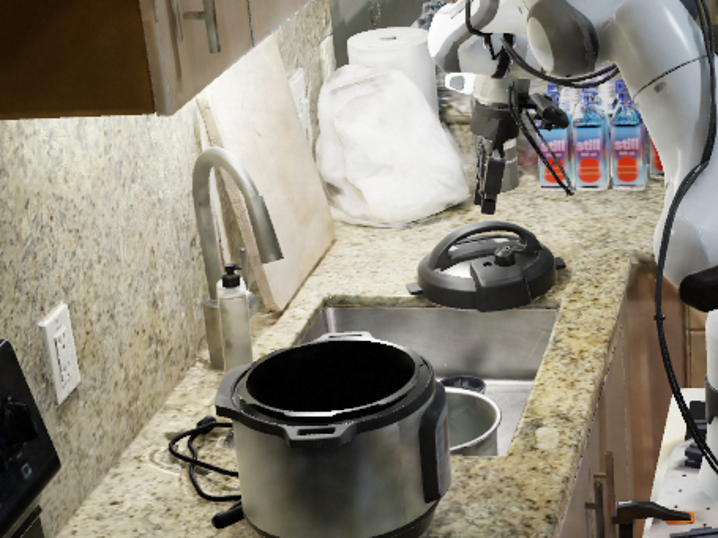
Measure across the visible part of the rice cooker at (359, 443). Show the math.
Real size ≈ 25.1 cm
Edges: (238, 476), (447, 420)
Size in pixels = sqrt((447 - 238)^2 + (476 - 420)^2) = 216 px
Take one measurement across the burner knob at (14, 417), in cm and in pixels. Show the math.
Real size ≈ 4.4 cm
Edges: (8, 402), (25, 441)
Size in pixels = sqrt((25 - 8)^2 + (441 - 402)^2) = 43 px
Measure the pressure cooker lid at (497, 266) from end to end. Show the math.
Real size ≈ 24.0 cm
Edges: (418, 266), (566, 266)
Size in pixels = 566 - 418 = 148 px
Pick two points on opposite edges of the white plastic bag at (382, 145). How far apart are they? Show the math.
Real size ≈ 31.3 cm
Edges: (355, 64), (408, 222)
Size in pixels = sqrt((408 - 355)^2 + (222 - 64)^2) = 167 px
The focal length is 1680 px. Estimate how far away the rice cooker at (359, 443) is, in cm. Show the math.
Depth = focal length * real size / size in pixels = 1680 * 25.1 / 216 = 195.2 cm
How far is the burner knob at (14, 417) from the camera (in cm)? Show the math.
Depth = focal length * real size / size in pixels = 1680 * 4.4 / 43 = 171.9 cm
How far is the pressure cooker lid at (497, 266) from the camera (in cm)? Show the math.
Depth = focal length * real size / size in pixels = 1680 * 24.0 / 148 = 272.4 cm
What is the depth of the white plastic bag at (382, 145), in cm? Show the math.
Depth = focal length * real size / size in pixels = 1680 * 31.3 / 167 = 314.9 cm
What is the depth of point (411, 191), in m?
2.940
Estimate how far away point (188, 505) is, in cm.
211.5
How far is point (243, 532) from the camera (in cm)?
204.4
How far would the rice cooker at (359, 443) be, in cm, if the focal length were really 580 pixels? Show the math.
Depth = focal length * real size / size in pixels = 580 * 25.1 / 216 = 67.4 cm
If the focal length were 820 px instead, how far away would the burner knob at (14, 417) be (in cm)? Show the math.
Depth = focal length * real size / size in pixels = 820 * 4.4 / 43 = 83.9 cm
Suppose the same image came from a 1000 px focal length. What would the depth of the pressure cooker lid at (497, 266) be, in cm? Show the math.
Depth = focal length * real size / size in pixels = 1000 * 24.0 / 148 = 162.2 cm
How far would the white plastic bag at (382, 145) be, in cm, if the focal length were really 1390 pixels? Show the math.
Depth = focal length * real size / size in pixels = 1390 * 31.3 / 167 = 260.5 cm
